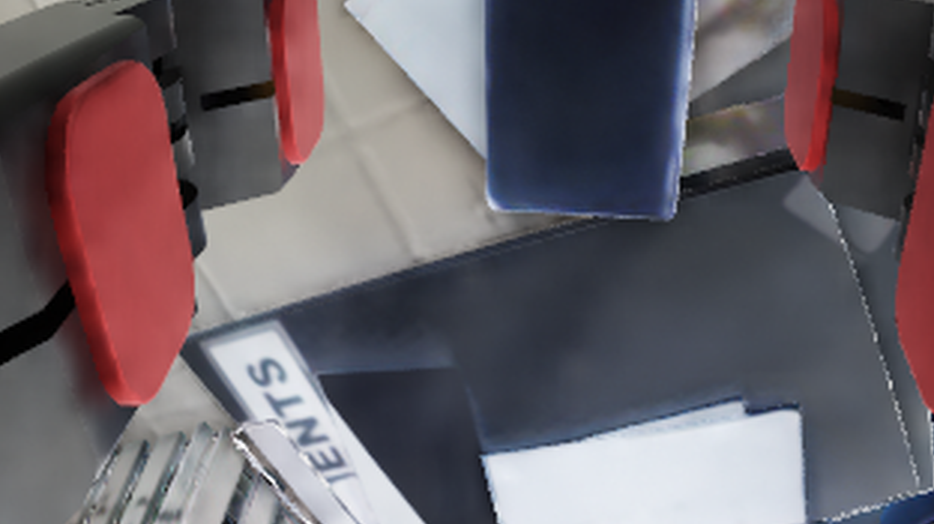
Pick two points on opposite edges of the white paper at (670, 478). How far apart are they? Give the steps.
Real span ~ 16.0 cm
Edges: (494, 508), (801, 457)
Span in the image = sqrt((801 - 494)**2 + (508 - 457)**2) = 311 px
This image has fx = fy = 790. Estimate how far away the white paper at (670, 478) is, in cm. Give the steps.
Distance = focal length * real span / span in the image = 790 * 16.0 / 311 = 40.6 cm
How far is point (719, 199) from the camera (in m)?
0.30
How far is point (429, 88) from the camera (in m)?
0.27
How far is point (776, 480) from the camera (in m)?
0.39
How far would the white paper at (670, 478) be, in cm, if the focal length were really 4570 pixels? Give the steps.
Distance = focal length * real span / span in the image = 4570 * 16.0 / 311 = 235.1 cm
